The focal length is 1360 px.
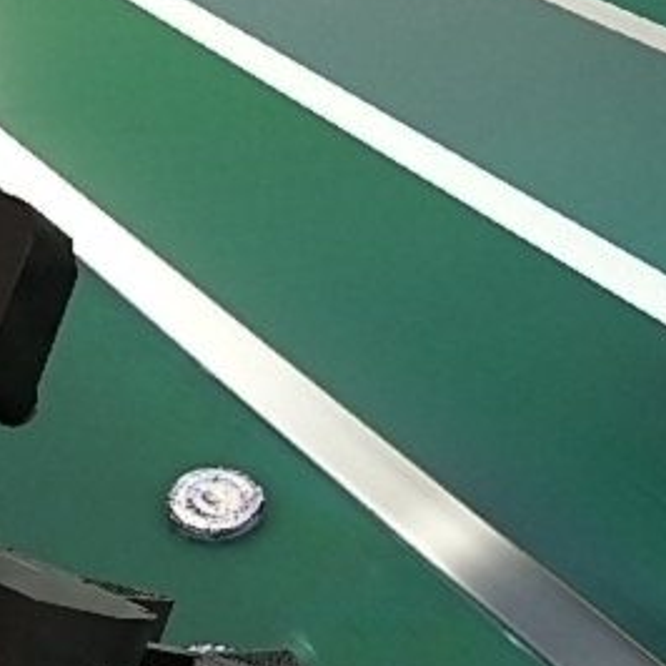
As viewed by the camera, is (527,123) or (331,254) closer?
(331,254)

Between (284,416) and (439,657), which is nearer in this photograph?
(439,657)

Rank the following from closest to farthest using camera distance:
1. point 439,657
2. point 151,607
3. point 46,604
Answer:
point 46,604 < point 151,607 < point 439,657

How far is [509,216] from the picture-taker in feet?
2.816

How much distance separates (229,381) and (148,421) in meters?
0.051

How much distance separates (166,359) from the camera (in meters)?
0.735

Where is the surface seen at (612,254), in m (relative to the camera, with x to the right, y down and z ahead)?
(0.166, -0.046, 0.824)

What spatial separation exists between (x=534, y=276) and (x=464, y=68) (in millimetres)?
286

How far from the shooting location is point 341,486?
65.2 centimetres

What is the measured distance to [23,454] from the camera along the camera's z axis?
0.668 meters

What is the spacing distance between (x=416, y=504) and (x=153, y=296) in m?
0.225

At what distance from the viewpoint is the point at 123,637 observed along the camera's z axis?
1.052 feet

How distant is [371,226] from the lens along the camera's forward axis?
0.845 m

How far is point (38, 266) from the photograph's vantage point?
299 millimetres

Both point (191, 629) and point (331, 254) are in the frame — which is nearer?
point (191, 629)

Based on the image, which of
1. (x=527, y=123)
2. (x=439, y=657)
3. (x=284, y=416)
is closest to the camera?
(x=439, y=657)

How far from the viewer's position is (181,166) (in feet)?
2.970

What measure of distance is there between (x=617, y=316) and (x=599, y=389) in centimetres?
6.9

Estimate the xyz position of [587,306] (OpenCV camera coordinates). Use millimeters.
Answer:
(143, -14, 776)

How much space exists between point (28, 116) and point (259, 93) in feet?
0.540

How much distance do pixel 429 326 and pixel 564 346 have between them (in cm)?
7.4

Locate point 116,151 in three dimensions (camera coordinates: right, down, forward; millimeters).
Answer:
(-146, -122, 922)

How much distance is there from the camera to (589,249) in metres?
0.828
